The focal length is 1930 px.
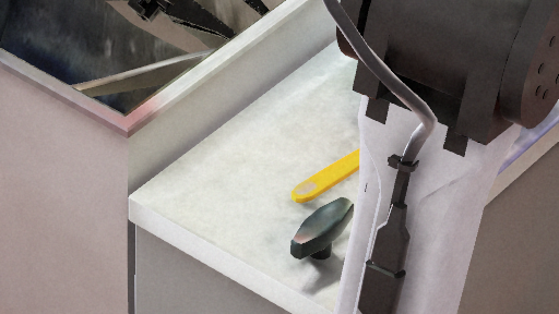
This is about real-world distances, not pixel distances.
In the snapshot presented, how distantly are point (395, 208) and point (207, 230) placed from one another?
47.1cm

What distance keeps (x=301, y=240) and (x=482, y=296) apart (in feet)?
0.839

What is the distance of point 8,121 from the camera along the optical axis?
1.387 meters

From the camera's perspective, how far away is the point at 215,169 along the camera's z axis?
4.456 feet

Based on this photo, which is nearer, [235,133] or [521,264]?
[235,133]

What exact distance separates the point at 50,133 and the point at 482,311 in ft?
1.199

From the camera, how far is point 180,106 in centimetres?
134.8

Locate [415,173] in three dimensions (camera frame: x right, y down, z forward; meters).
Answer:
(0.060, 0.007, 0.849)

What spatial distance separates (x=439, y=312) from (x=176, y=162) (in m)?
0.497

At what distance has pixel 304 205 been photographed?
4.374ft

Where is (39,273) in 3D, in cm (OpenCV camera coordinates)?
(-18.1, 8.8, 146.3)

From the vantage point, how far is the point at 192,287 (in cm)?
134.7

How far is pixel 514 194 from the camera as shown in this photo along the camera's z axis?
1.433 meters

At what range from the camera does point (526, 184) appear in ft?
4.739

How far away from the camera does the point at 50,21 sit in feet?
6.237

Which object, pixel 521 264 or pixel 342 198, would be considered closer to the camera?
pixel 342 198

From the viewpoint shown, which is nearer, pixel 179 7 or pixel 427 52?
pixel 427 52

